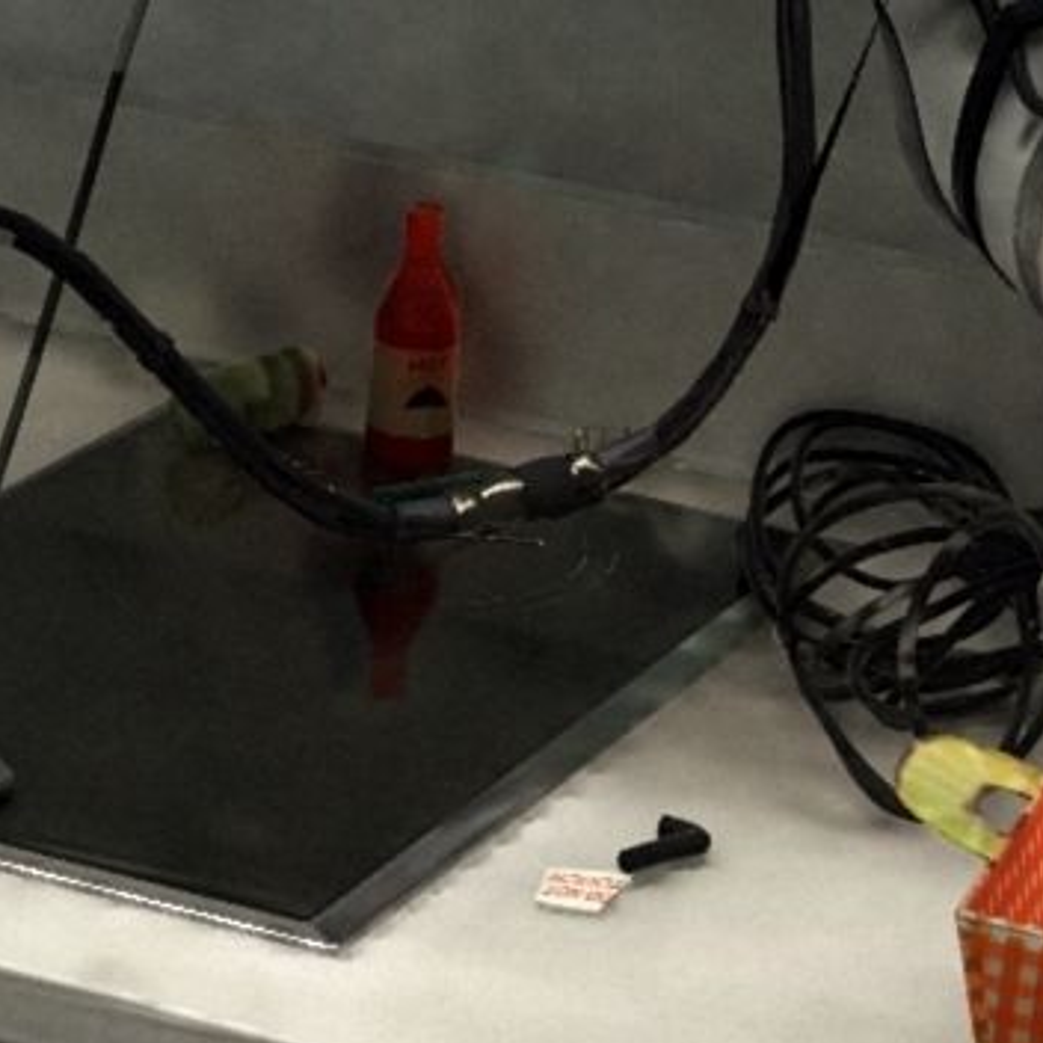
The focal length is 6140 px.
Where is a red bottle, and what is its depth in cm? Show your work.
Position in the image: (422, 354)
Edge pixels: (406, 471), (426, 208)
Size in the image = √((426 − 406)² + (471 − 208)²) = 264 px
Physical size ≈ 10.6 cm
Distance = focal length × physical size ÷ size in the image = 6140 × 10.6 ÷ 264 = 246.5 cm
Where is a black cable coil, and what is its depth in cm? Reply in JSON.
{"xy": [890, 653], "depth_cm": 229.4}
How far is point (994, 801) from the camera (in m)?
2.211
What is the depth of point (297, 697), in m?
2.226
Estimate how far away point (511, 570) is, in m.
2.368
